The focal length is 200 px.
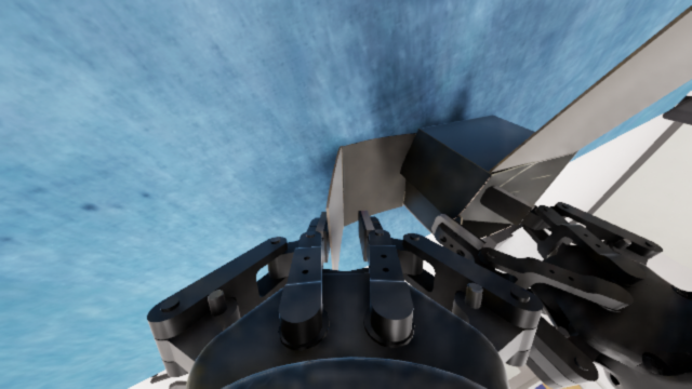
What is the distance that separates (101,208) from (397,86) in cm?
24.3

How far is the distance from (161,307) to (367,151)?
0.174 meters

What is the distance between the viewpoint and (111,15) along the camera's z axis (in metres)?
0.097

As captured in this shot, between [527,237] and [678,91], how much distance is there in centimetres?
37.1

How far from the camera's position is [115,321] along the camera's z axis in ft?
0.714

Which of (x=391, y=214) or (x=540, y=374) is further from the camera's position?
(x=391, y=214)

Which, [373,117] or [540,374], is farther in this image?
[373,117]

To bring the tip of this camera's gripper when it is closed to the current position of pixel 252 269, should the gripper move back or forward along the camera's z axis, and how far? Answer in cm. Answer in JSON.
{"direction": "back", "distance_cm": 6.5}

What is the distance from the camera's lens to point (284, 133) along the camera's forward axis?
0.162m

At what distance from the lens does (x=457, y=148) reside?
0.173 m

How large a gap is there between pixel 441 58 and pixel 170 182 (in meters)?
0.238

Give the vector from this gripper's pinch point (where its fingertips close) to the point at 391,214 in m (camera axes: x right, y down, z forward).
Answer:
(0.065, 0.004, 0.131)

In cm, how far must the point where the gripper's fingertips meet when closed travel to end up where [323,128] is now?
8.4

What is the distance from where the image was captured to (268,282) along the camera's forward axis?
10.7 centimetres

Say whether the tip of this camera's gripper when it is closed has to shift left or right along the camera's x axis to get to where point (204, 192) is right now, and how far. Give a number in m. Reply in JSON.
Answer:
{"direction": "left", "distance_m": 0.115}

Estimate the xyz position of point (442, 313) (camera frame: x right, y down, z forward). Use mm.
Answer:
(31, 38, 65)

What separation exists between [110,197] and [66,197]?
21 mm

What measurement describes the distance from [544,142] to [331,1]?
160 mm

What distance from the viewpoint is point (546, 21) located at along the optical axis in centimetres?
18.7

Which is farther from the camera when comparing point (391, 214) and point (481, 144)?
point (391, 214)

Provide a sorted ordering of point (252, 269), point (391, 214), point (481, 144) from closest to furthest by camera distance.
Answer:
point (252, 269) < point (481, 144) < point (391, 214)

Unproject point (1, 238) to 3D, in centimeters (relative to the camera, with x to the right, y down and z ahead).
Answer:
(-22.9, 2.9, 13.5)

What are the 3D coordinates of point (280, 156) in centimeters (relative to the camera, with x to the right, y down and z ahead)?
(-5.5, -3.2, 17.2)

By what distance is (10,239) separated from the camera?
0.451 ft

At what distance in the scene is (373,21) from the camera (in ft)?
0.451

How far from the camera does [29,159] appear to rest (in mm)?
117

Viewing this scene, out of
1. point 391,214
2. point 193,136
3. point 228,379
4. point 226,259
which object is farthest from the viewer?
point 391,214
